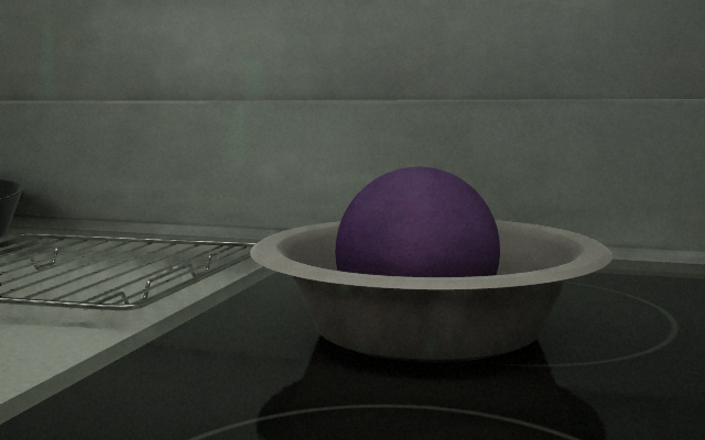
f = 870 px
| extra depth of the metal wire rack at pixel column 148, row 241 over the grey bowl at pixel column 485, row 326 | 23.6 centimetres |
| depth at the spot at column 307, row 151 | 60.4 centimetres |
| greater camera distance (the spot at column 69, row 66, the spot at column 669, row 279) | the spot at column 69, row 66 |
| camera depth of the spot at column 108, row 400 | 30.1 centimetres |
